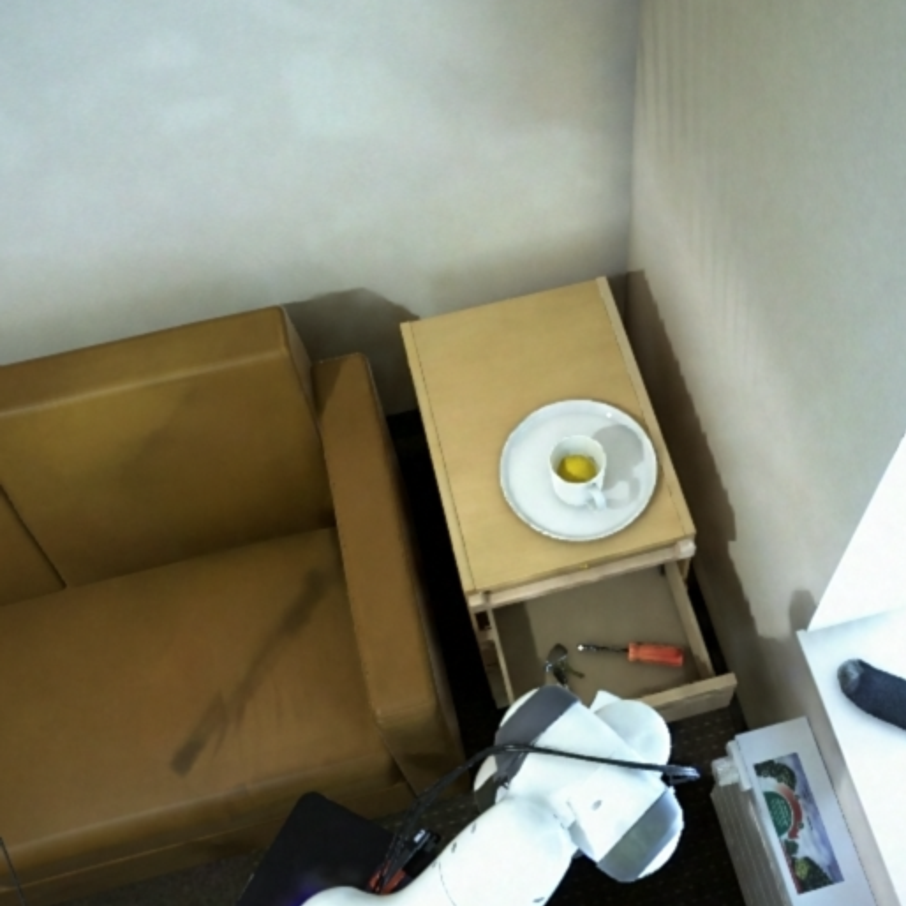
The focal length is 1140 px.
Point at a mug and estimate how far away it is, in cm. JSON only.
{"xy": [591, 446], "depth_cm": 187.8}
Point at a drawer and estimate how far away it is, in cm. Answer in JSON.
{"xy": [520, 589], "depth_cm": 188.2}
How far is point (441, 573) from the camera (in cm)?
265.7
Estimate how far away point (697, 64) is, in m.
1.618
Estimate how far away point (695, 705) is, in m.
1.887
